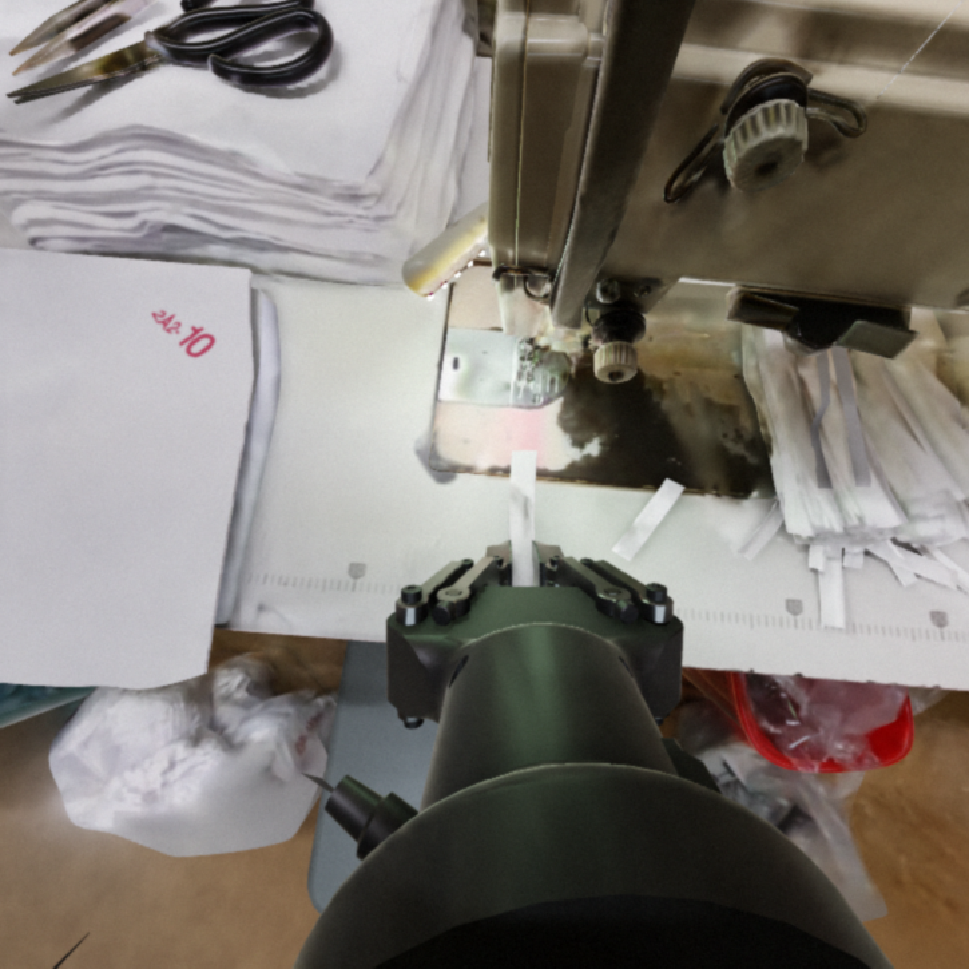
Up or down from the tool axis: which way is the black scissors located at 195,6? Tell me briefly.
Move up.
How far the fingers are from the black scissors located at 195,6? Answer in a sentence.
The distance from the fingertips to the black scissors located at 195,6 is 17.7in.
